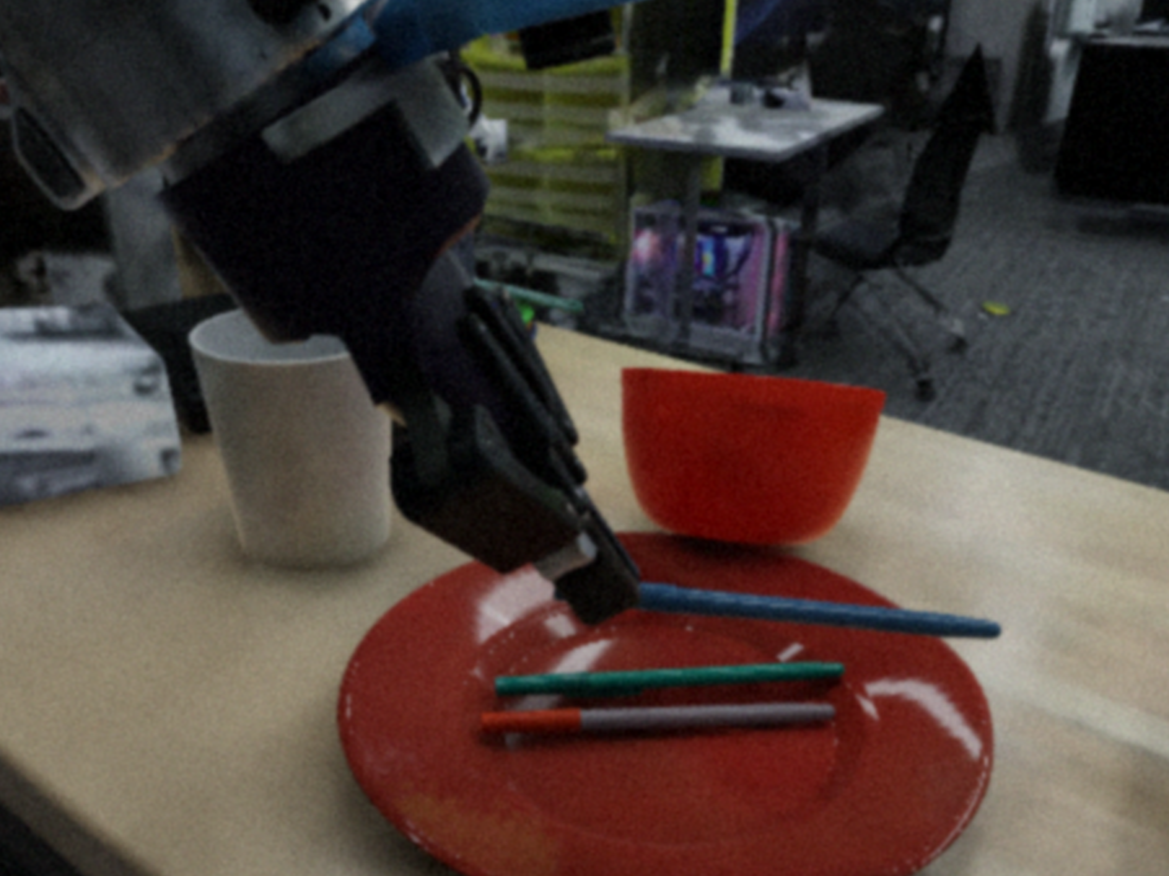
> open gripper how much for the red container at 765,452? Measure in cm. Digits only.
8.3
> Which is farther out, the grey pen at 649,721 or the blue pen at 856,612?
grey pen
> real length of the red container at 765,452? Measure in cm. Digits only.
12.2
